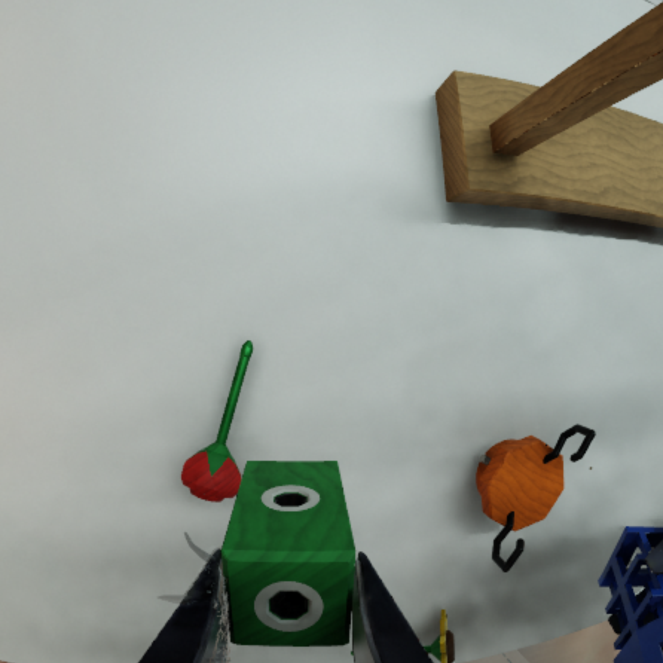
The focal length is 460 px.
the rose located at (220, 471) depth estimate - 20.9 centimetres
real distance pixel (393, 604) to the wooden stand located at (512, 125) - 20.8 centimetres
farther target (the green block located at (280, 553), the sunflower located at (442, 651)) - The sunflower
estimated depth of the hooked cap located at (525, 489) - 23.3 centimetres
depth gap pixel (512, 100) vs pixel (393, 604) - 14.1 centimetres
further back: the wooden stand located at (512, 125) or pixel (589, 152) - Pixel (589, 152)
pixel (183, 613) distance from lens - 7.3 centimetres
